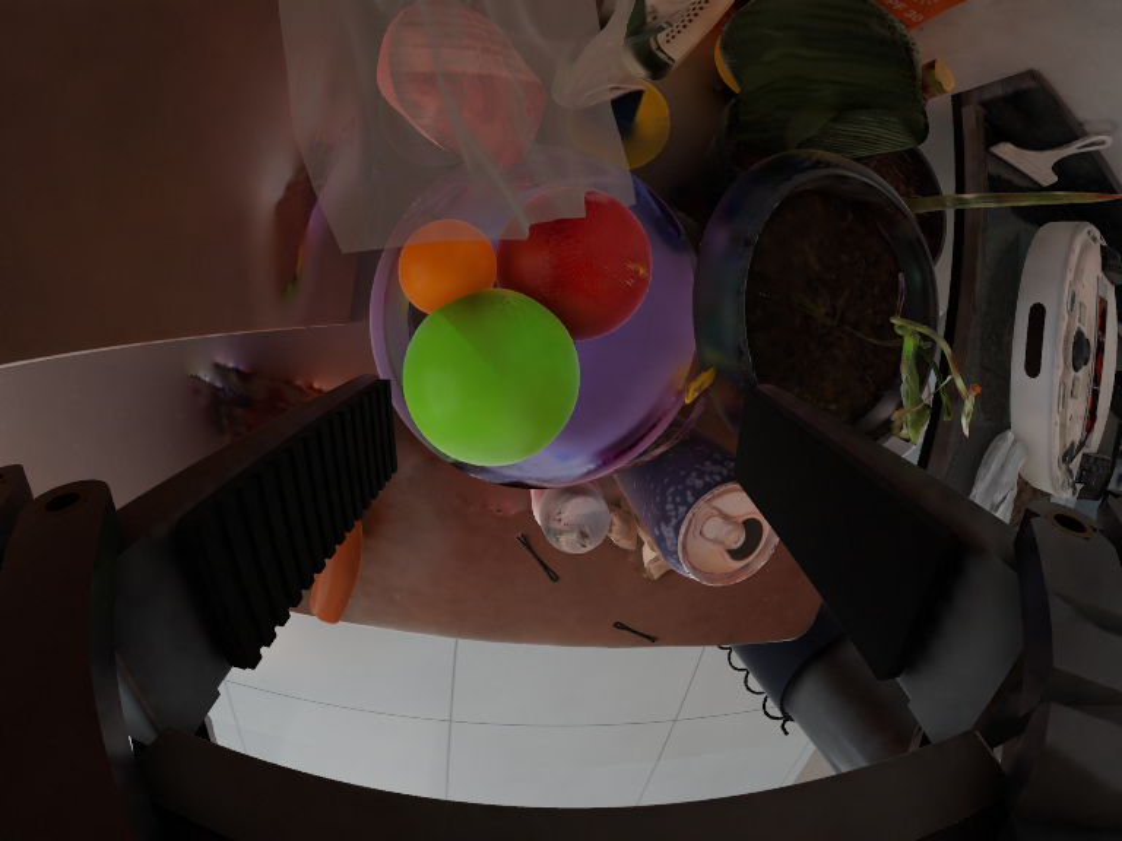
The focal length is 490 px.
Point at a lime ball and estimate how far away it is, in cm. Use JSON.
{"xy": [498, 397], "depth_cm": 16.2}
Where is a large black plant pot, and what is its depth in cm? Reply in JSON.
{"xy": [856, 305], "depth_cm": 24.4}
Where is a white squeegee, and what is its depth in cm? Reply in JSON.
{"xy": [1043, 159], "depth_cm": 30.5}
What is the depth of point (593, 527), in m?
0.28
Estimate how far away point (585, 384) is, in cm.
29.5
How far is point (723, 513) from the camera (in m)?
0.22
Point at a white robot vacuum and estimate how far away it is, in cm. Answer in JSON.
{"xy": [1083, 251], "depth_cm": 28.8}
